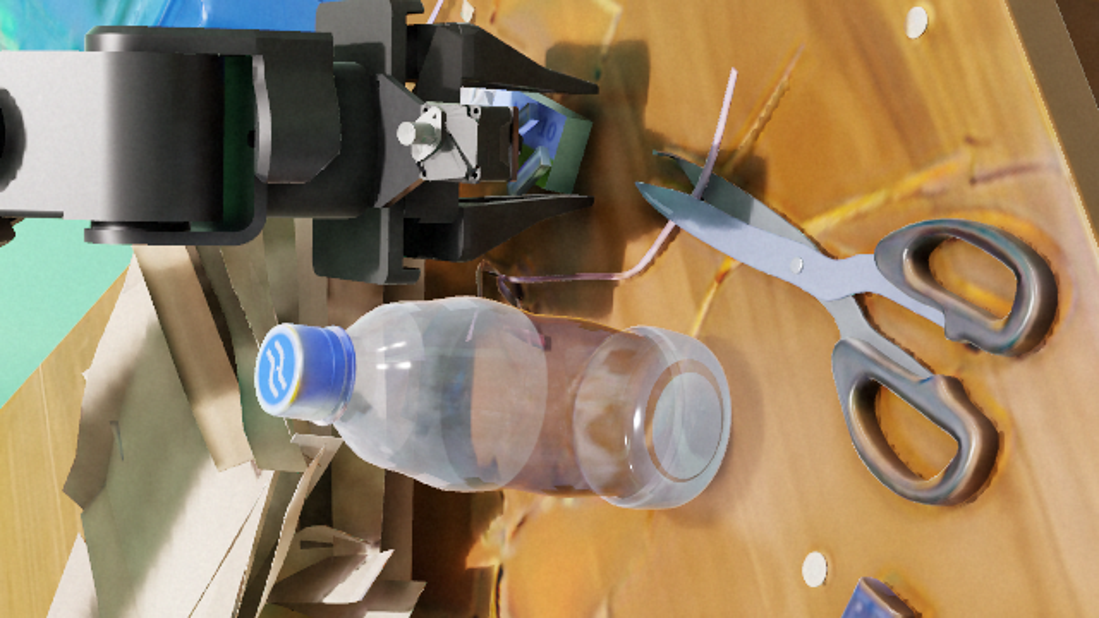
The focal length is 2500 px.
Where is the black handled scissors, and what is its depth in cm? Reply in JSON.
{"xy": [785, 260], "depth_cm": 85.2}
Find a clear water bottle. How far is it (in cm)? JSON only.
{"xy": [447, 399], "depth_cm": 80.2}
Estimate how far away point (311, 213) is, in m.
0.893
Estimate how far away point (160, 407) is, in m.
1.075
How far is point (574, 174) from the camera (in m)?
0.964
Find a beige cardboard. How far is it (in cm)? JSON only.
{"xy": [260, 591], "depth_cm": 101.4}
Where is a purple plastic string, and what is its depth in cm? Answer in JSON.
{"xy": [634, 272], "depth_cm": 92.4}
